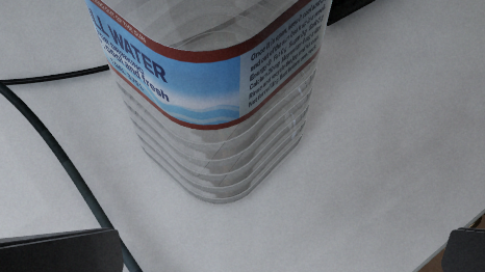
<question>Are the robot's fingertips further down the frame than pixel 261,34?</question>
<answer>Yes</answer>
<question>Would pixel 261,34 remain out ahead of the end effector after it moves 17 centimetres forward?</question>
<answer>No</answer>
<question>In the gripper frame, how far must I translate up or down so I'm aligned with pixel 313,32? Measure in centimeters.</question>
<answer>Down: 1 centimetre</answer>
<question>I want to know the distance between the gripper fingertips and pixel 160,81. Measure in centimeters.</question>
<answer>Approx. 15 centimetres</answer>
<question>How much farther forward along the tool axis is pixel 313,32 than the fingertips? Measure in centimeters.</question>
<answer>Approx. 18 centimetres</answer>
